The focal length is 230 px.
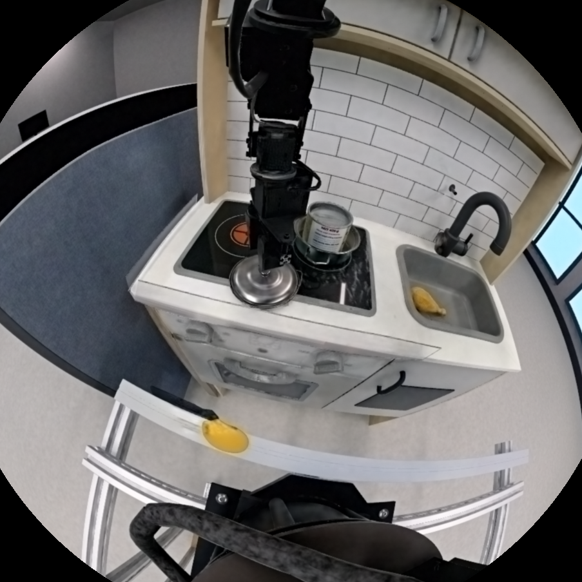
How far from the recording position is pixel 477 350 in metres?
0.273

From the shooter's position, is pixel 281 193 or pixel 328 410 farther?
pixel 328 410

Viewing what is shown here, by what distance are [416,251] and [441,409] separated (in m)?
0.929

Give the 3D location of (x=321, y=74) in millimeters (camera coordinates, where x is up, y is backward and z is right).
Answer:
(322, -236, 47)

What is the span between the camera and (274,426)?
2.496 feet

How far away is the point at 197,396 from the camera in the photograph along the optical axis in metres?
0.784

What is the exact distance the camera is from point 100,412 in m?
0.638

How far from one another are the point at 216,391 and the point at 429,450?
37.99 inches

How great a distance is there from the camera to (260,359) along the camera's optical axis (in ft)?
1.159

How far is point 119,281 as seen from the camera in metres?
0.393

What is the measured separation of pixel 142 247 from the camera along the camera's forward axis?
0.450 metres

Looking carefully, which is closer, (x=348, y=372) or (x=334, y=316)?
(x=334, y=316)

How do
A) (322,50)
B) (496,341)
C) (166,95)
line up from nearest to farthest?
1. (322,50)
2. (496,341)
3. (166,95)

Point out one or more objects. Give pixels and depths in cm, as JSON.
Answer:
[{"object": "yellow brown toy chicken drumstick", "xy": [426, 303], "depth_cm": 36.7}, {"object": "gray stove knob", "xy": [322, 362], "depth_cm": 29.2}, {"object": "oven door", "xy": [271, 372], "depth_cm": 39.1}]

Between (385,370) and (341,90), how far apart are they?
434 mm

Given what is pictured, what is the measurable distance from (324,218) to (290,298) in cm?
12.7

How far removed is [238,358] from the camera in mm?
367

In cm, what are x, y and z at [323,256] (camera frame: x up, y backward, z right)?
(4.6, -30.9, 4.4)
